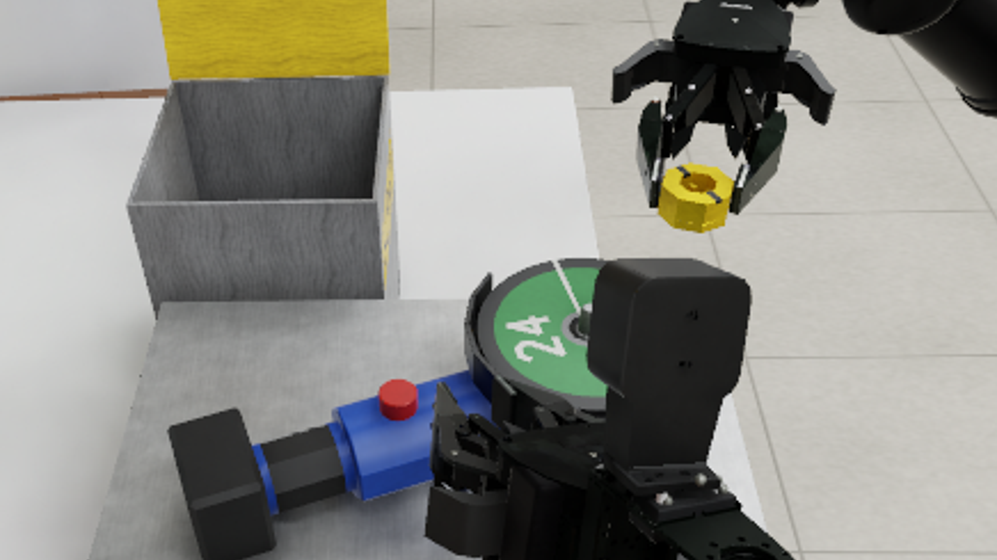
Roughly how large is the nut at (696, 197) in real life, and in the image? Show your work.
Actual size ≈ 4.2 cm
Opposite edges: (661, 191), (728, 204)
Size in the image = √((728 - 661)² + (204 - 191)²) = 68 px
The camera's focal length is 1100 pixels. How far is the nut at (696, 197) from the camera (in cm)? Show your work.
Distance from the camera = focal length × actual size / size in the image = 1100 × 4.2 / 68 = 67.9 cm
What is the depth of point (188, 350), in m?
0.821
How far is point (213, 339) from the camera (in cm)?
82.8
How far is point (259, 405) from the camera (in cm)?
77.5
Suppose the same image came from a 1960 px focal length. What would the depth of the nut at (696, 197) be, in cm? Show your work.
Distance from the camera = focal length × actual size / size in the image = 1960 × 4.2 / 68 = 121.1 cm
